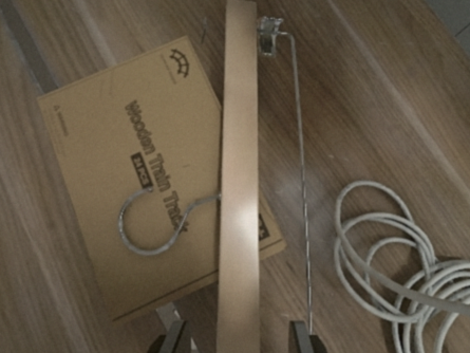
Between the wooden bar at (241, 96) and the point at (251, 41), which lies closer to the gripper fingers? From the fingertips, the nearer of the wooden bar and the point at (251, 41) is the wooden bar.
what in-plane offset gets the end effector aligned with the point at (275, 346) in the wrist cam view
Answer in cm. The sideways and vertical offset from the gripper's axis to the point at (275, 346) is 3.0 centimetres right and 12.1 centimetres down.
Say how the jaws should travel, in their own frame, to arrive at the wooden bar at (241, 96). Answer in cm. Using the gripper's own axes, the move from the fingertips to the wooden bar at (241, 96) is 0.3 centimetres left, 12.6 centimetres up and 9.5 centimetres forward.
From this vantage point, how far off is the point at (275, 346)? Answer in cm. The distance between the lens and the point at (275, 346) is 20.6 centimetres.
